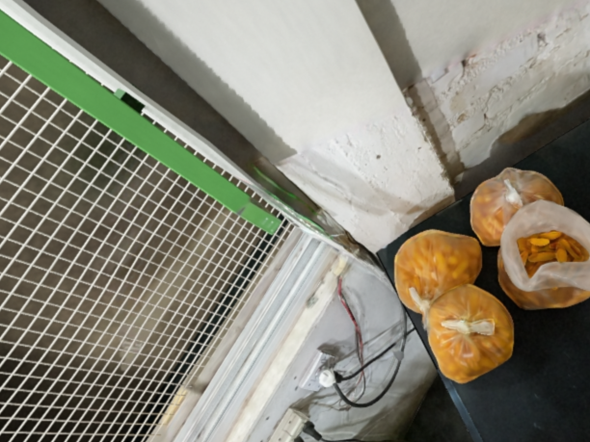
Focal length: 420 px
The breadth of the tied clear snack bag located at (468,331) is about 14.3 centimeters.
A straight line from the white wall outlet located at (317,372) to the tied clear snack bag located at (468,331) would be 46.7 centimeters long.
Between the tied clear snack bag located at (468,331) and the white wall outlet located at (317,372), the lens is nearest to the tied clear snack bag.
